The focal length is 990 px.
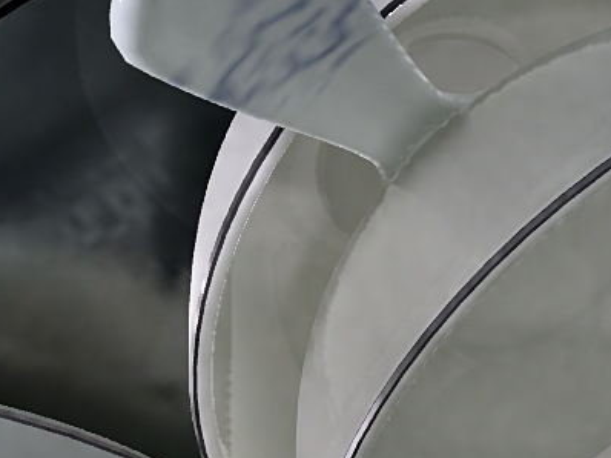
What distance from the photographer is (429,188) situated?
4.38 inches

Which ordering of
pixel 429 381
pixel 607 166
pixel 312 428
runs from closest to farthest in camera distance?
pixel 607 166 → pixel 312 428 → pixel 429 381

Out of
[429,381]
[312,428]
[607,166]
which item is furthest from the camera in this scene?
[429,381]

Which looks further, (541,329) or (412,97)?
(541,329)

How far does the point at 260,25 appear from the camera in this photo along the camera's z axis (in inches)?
2.93

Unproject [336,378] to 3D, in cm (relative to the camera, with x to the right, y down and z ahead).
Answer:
(0.4, 1.7, 11.0)

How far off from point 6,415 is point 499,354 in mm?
86

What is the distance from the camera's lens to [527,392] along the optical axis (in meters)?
0.18

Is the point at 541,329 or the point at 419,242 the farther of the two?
the point at 541,329

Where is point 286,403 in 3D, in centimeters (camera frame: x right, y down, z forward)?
(-0.3, 3.0, 17.0)

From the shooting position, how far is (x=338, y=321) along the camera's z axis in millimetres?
116

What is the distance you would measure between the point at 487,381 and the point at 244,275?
50 millimetres

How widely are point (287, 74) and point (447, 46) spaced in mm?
100

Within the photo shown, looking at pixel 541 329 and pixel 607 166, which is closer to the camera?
pixel 607 166

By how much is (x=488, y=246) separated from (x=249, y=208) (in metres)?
0.03

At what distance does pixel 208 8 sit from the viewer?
0.222 ft

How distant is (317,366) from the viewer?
11.9 cm

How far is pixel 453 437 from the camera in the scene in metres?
0.17

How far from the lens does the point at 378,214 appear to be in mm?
120

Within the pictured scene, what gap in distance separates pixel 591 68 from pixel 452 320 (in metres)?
0.03

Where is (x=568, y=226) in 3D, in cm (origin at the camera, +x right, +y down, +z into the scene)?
(4.6, 0.0, 17.2)

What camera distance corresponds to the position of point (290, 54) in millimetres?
81
